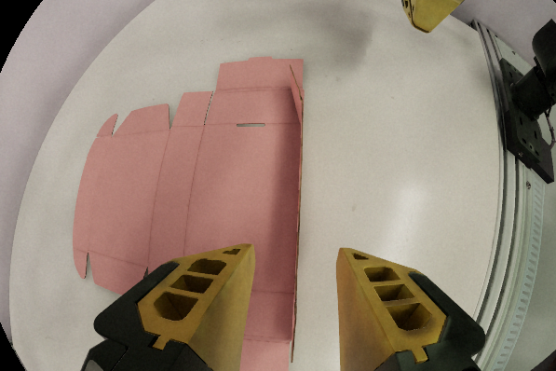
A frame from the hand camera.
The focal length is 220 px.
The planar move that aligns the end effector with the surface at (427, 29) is 9 cm right and 12 cm up.
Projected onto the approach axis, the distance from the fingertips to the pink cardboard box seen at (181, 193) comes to 9 cm.
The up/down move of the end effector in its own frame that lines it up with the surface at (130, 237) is 5 cm down.
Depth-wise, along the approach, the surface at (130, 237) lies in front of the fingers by 5 cm.
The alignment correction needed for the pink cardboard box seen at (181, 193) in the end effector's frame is 11 cm left and 2 cm down.
